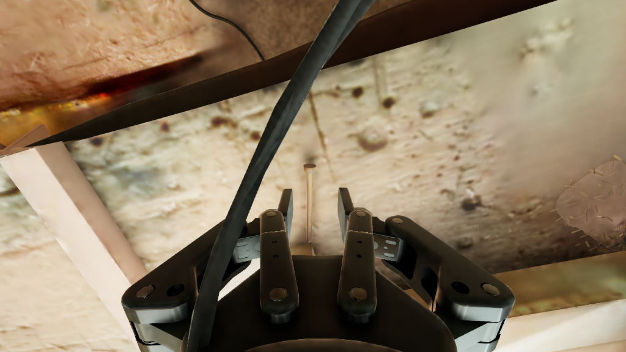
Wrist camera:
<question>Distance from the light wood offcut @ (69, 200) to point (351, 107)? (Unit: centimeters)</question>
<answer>about 21.0 centimetres</answer>
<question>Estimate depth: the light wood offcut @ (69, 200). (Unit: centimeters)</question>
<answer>about 16.9 centimetres</answer>
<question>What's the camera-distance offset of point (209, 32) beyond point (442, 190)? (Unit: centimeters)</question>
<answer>about 55.5 centimetres</answer>
